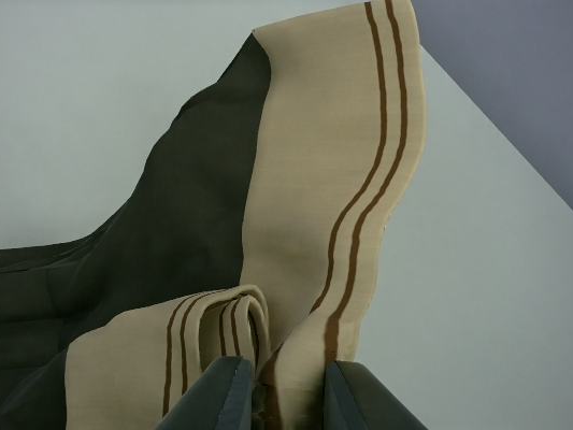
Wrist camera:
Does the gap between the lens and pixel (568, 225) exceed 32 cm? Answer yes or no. Yes
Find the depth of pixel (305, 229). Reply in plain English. It's roughly 14.5 cm from the lens.
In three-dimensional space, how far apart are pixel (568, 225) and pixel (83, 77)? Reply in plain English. About 33.4 cm apart.
